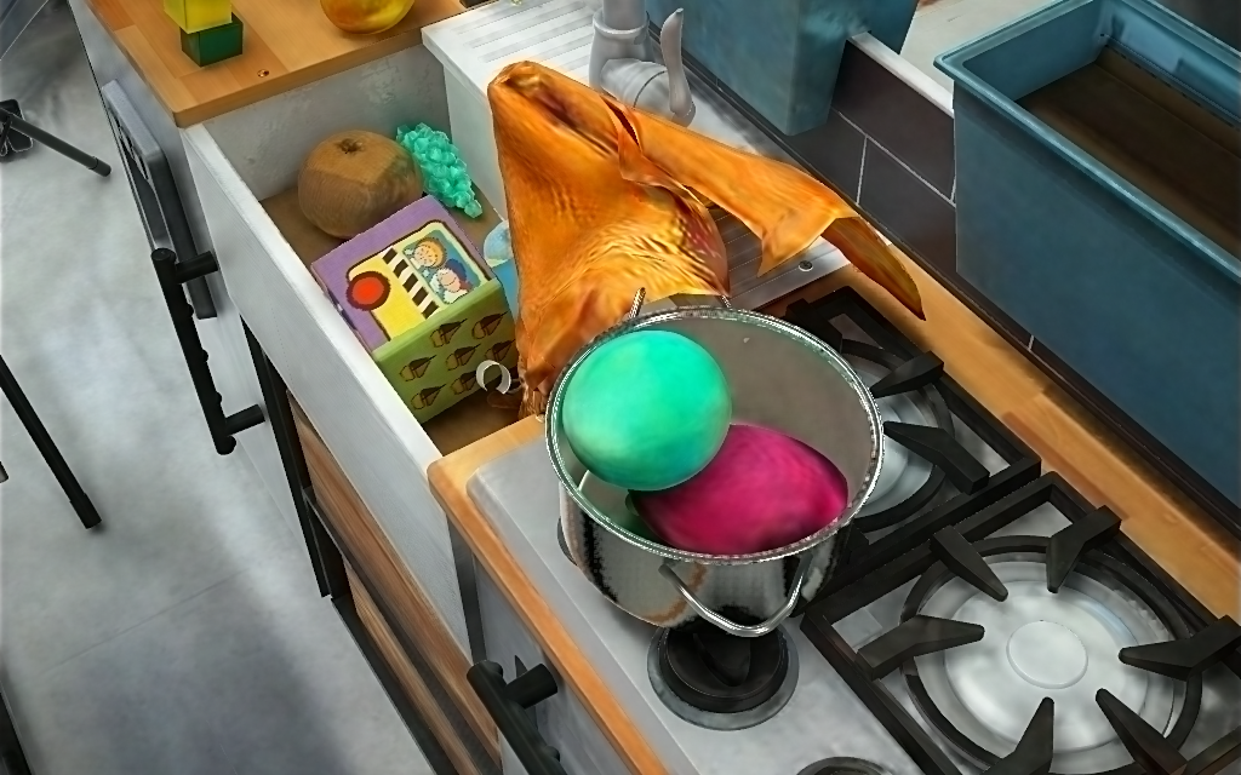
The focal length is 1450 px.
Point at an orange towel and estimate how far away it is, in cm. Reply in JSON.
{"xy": [564, 167], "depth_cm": 65.4}
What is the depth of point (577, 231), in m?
0.642
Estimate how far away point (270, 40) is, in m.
0.913
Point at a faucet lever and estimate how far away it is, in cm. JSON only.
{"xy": [662, 89], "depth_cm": 76.7}
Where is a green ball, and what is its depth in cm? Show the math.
Pixel: (645, 395)
Opposite edges: (588, 469), (706, 352)
Size in pixels = √((706 - 588)² + (469 - 352)²) = 166 px
Real size ≈ 6.3 cm
Distance = focal length · real size / size in pixels = 1450 · 6.3 / 166 = 55.0 cm
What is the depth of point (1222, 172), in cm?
59.2
